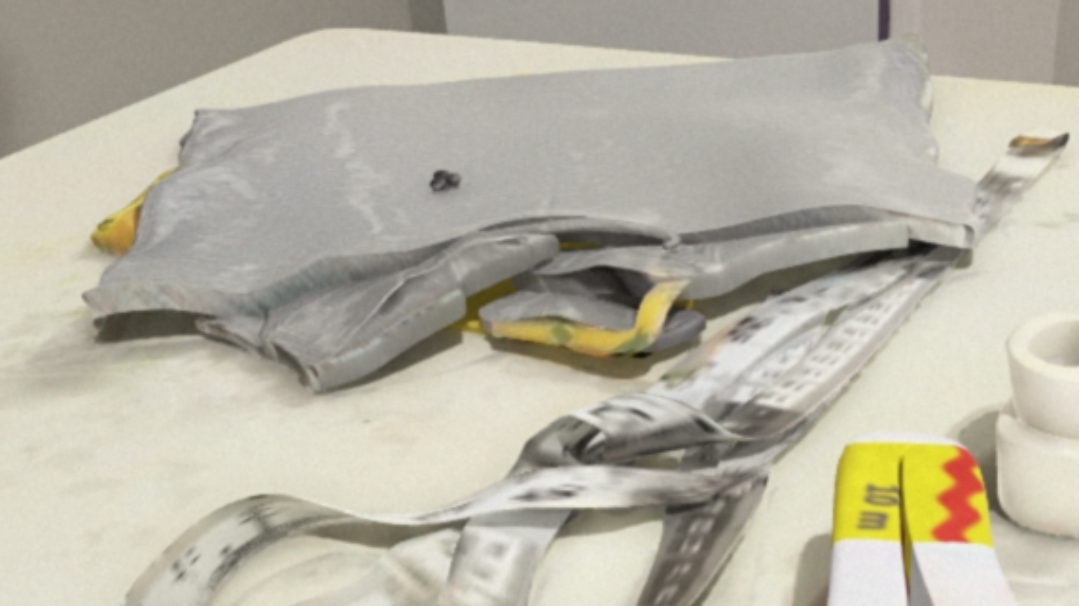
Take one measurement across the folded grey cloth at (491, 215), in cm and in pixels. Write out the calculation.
True size ≈ 31.0 cm
Endpoints: (104, 271), (938, 152)
Apparent size = √((938 - 104)² + (271 - 152)²) = 842 px
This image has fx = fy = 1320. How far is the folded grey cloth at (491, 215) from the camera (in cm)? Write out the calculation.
Distance from the camera = focal length · true size / apparent size = 1320 · 31.0 / 842 = 48.6 cm
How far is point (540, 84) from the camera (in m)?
0.621
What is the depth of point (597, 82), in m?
0.615
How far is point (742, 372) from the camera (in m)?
0.391
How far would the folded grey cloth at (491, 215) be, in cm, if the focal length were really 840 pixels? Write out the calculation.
Distance from the camera = focal length · true size / apparent size = 840 · 31.0 / 842 = 30.9 cm
